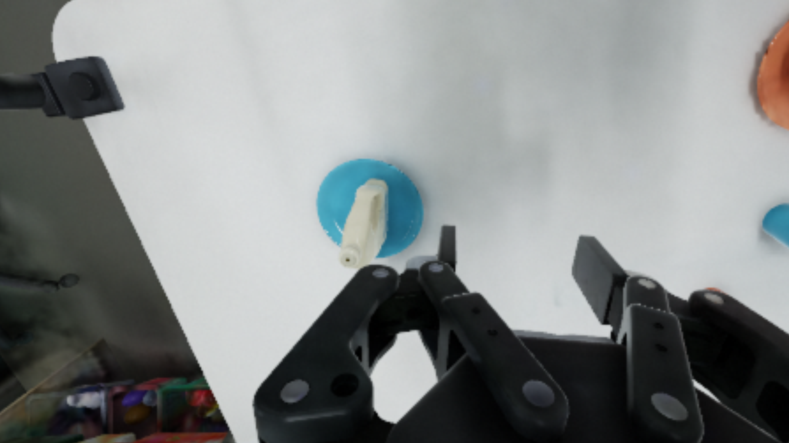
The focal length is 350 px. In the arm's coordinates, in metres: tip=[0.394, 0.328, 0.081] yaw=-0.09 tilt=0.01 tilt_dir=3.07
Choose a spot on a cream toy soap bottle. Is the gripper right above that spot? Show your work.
Cream toy soap bottle: at (362, 216)
Going straight down, the gripper lands at: (489, 166)
Error right in the image ≈ -0.096 m
Error up in the image ≈ -0.026 m
Image right, in the arm's axes = (cos(yaw), sin(yaw)) = (cos(-0.09), sin(-0.09)) = (0.996, -0.090)
Image up, in the arm's axes = (-sin(yaw), cos(yaw)) = (0.090, 0.996)
Move = error right * image right + error up * image up = -0.096 * (0.996, -0.090) + (-0.026) * (0.090, 0.996) = (-0.098, -0.017) m
Goal = tip + move = (0.394, 0.328) + (-0.098, -0.017) = (0.296, 0.311) m
Distance to move = sqrt((-0.098)^2 + (-0.017)^2) = 0.099 m
Lined up (within 0.02 m)? 0.099 >= 0.02, so no
